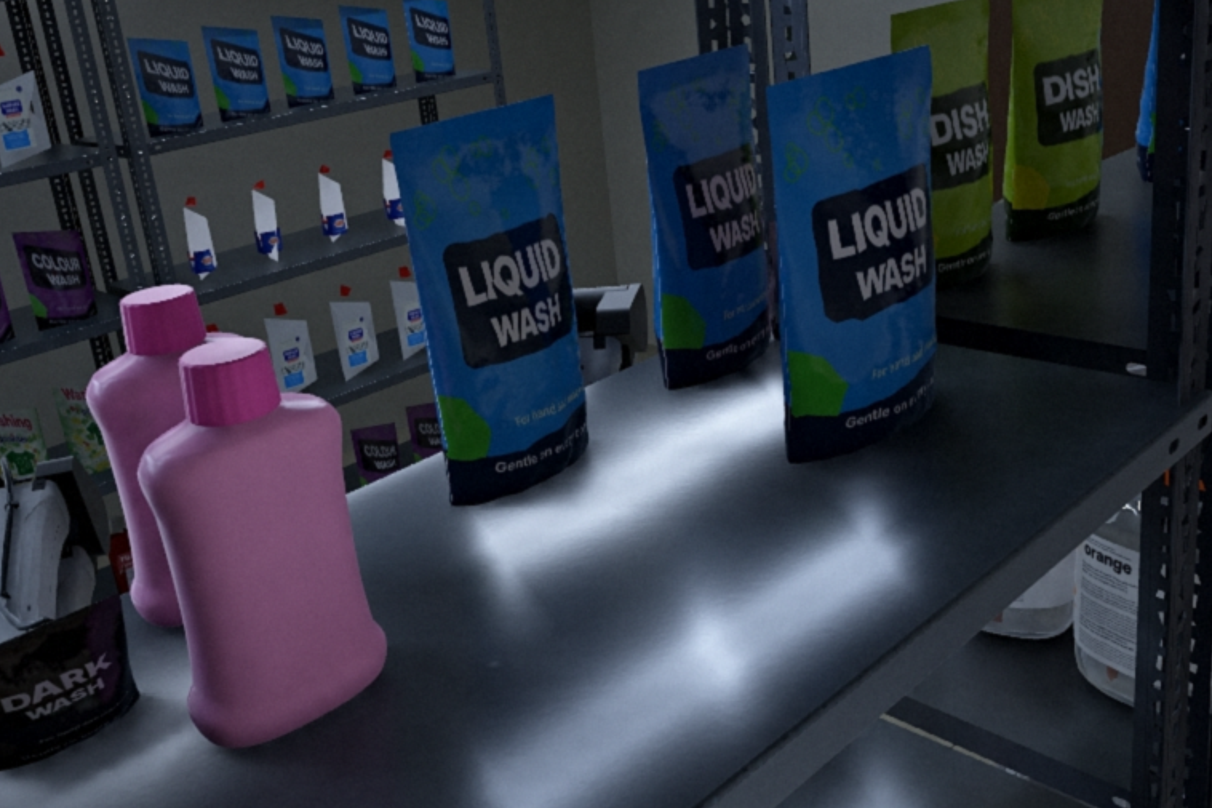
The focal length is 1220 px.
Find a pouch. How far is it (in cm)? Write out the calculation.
Location: (709, 111)
Edges: (694, 56), (716, 379)
Size in the image = √((716 - 694)² + (379 - 56)²) = 324 px
Physical size ≈ 24.1 cm
Distance from the camera = focal length · physical size / size in the image = 1220 · 24.1 / 324 = 90.7 cm
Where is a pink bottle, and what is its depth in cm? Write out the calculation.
Location: (237, 525)
Edges: (215, 341), (299, 727)
Size in the image = √((299 - 215)² + (727 - 341)²) = 395 px
Physical size ≈ 18.3 cm
Distance from the camera = focal length · physical size / size in the image = 1220 · 18.3 / 395 = 56.5 cm
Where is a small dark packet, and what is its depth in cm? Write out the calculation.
Location: (18, 712)
Edges: (30, 630), (77, 742)
Size in the image = √((77 - 30)² + (742 - 630)²) = 121 px
Physical size ≈ 5.7 cm
Distance from the camera = focal length · physical size / size in the image = 1220 · 5.7 / 121 = 57.5 cm
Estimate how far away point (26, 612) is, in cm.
89.1
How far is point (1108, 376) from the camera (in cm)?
85.7
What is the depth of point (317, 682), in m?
0.571
